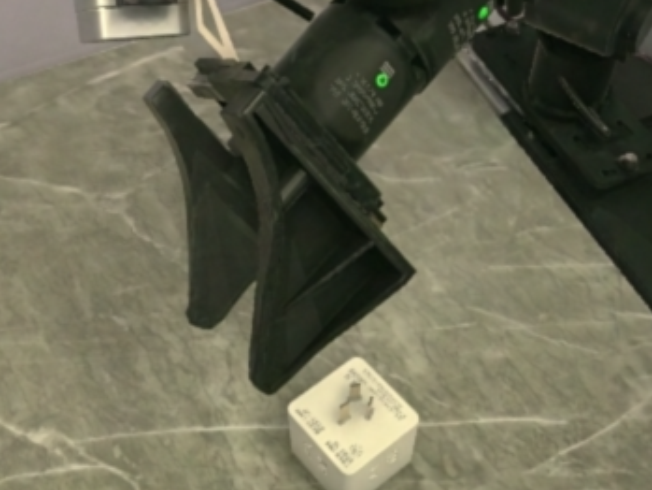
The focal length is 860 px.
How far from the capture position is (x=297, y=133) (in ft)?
1.048

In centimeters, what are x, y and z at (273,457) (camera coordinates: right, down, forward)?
(-3.5, 14.1, 56.2)

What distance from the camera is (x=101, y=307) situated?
0.636m

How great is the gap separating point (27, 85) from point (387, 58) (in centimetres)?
51.3

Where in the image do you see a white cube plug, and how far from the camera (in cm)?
(350,444), 50.5 cm

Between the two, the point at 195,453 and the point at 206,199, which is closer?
the point at 206,199

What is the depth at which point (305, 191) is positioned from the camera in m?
0.337

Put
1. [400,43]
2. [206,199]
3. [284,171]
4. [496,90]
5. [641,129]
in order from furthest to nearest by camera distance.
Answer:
[496,90] → [641,129] → [206,199] → [400,43] → [284,171]

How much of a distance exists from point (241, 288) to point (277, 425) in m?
0.167

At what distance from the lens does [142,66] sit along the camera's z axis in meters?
0.801

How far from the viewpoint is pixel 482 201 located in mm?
698

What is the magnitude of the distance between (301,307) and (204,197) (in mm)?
100

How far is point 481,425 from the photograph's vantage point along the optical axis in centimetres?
57.7

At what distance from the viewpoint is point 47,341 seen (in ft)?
2.028

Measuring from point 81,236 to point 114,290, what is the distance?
0.063 meters

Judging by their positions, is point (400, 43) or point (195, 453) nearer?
point (400, 43)

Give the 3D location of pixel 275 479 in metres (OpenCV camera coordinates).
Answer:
(-0.033, 0.153, 0.552)

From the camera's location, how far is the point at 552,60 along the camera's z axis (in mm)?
687
